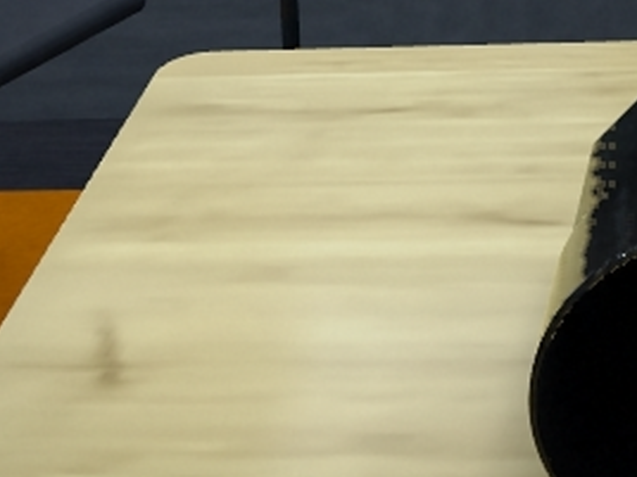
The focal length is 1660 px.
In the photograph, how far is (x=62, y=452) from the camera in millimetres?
409

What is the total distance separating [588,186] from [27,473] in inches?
5.97

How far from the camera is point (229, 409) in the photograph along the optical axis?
416 millimetres

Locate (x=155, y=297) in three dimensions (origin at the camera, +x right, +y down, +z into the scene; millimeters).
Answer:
(-45, 16, 468)

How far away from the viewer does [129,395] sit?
16.81 inches

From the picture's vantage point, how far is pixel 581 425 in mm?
362

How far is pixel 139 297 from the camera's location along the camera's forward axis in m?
0.469

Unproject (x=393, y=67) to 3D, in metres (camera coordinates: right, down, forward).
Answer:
(0.027, -0.061, 0.588)

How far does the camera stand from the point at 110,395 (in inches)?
16.85

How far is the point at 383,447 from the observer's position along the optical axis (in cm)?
39.5

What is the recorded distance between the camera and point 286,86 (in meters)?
0.584

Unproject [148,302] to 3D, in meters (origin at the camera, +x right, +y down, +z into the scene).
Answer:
(-0.047, 0.018, 0.466)

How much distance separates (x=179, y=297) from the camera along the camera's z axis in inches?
18.35
